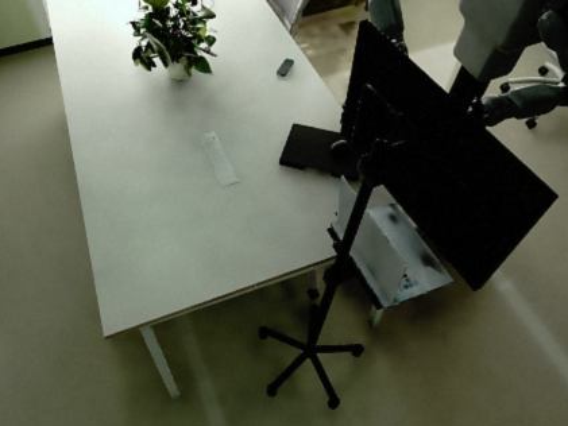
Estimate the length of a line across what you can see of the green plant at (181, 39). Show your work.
True size: about 36.1 cm
Endpoints: (138, 39), (215, 39)
Size in the image = 215 - 138 = 77 px
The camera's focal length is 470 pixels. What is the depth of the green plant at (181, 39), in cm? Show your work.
Depth = focal length * true size / size in the image = 470 * 36.1 / 77 = 220.4 cm
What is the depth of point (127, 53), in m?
2.317
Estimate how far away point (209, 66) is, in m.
2.160
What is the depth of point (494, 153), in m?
0.910
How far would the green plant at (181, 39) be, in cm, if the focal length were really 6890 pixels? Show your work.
Depth = focal length * true size / size in the image = 6890 * 36.1 / 77 = 3230.2 cm
